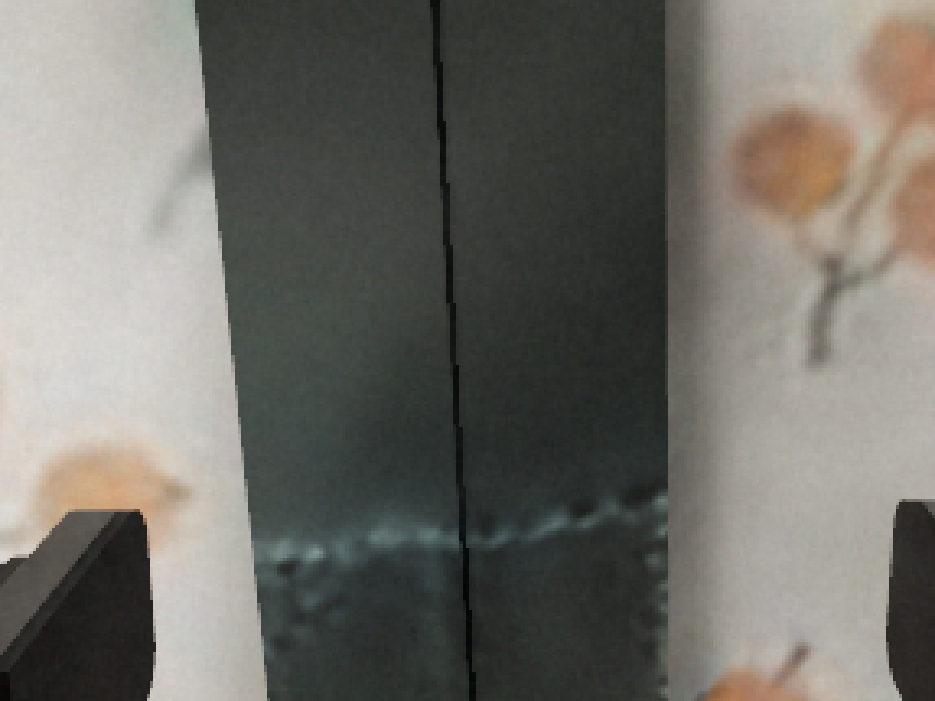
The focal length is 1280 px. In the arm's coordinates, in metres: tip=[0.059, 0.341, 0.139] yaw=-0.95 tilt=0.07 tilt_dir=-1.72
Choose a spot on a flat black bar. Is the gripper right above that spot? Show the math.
Flat black bar: pixel (509, 568)
Going straight down, the gripper lands at: (512, 431)
Offset right in the image: about -0.001 m
Offset up in the image: about -0.022 m
Image right, in the arm's axes = (cos(yaw), sin(yaw)) = (cos(-0.95), sin(-0.95)) = (0.582, -0.813)
Image up, in the arm's axes = (-sin(yaw), cos(yaw)) = (0.813, 0.582)
Move = offset right * image right + offset up * image up = -0.001 * (0.582, -0.813) + (-0.022) * (0.813, 0.582) = (-0.018, -0.012) m
Target = tip + move = (0.059, 0.341) + (-0.018, -0.012) = (0.041, 0.329) m
Distance to move = sqrt((-0.018)^2 + (-0.012)^2) = 0.022 m
Lined up (within 0.02 m)? 0.022 >= 0.02, so no
